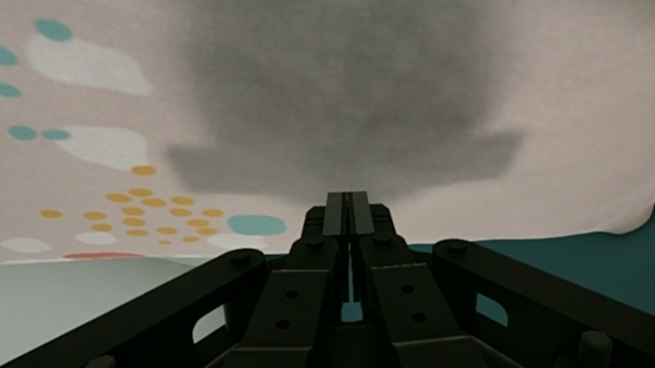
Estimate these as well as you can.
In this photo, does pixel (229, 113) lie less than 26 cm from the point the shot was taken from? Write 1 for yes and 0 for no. 1
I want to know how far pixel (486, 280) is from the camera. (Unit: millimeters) approx. 95 mm
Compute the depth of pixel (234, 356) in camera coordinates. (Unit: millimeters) approx. 67 mm
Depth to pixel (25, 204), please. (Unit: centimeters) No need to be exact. approx. 18 cm
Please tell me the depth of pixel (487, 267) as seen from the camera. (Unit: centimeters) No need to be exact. approx. 10 cm
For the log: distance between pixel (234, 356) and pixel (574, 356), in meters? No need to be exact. approx. 0.06 m
